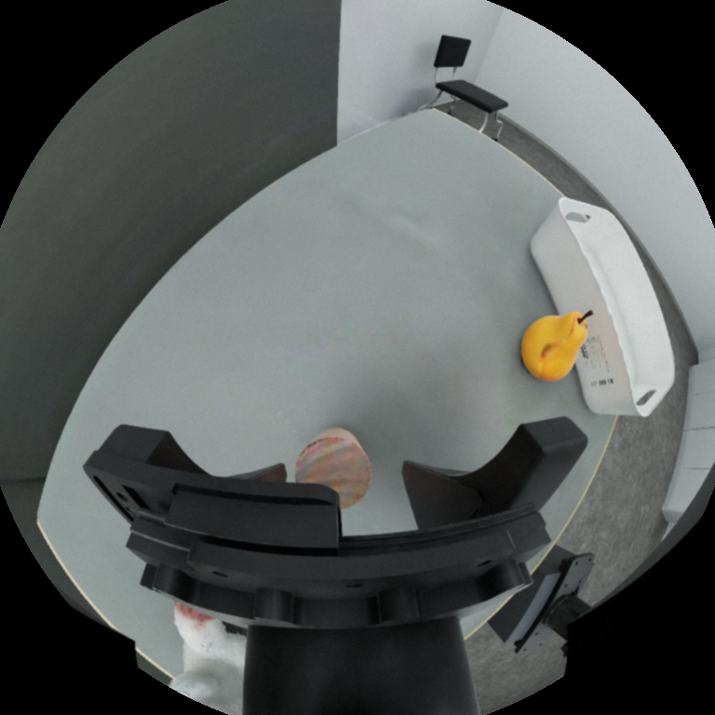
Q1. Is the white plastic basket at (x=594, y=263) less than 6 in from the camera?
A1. No.

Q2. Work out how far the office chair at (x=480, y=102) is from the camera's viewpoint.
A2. About 37.1 in.

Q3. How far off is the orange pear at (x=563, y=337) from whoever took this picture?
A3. About 7.7 in.

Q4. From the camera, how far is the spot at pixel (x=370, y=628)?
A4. About 1.2 in.

